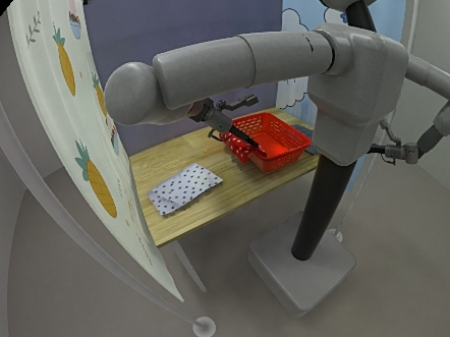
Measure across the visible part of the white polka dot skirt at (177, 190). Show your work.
Real size ≈ 26.1 cm
Edge pixels: (154, 205), (209, 171)
Size in pixels = √((209 − 154)² + (205 − 171)²) = 65 px
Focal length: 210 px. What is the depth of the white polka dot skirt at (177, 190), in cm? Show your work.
Distance from the camera = focal length × real size ÷ size in pixels = 210 × 26.1 ÷ 65 = 84.3 cm
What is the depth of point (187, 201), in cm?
71.9
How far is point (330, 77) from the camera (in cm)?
38.8
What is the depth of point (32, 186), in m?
0.15
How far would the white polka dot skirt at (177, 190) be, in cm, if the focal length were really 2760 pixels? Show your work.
Distance from the camera = focal length × real size ÷ size in pixels = 2760 × 26.1 ÷ 65 = 1108.2 cm
